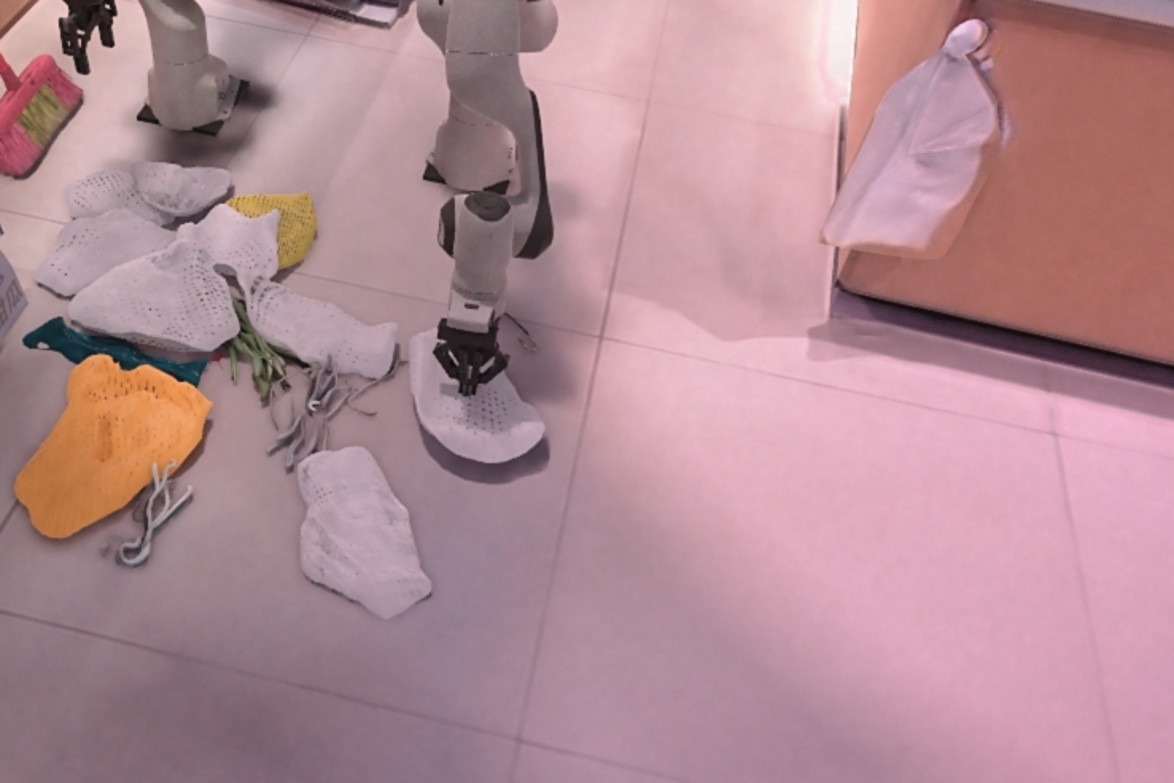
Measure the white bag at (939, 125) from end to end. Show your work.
Actual span ≈ 37.9 cm
Endpoints: (879, 254), (986, 28)
Span in pixels = √((986 − 879)² + (254 − 28)²) = 250 px
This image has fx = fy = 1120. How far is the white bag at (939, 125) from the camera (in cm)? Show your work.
Depth = focal length × actual span ÷ span in pixels = 1120 × 37.9 ÷ 250 = 169.8 cm
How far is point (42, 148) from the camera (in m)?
2.197
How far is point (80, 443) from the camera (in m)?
1.696
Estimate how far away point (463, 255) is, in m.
1.668
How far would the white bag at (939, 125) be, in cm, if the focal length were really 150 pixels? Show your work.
Depth = focal length × actual span ÷ span in pixels = 150 × 37.9 ÷ 250 = 22.7 cm
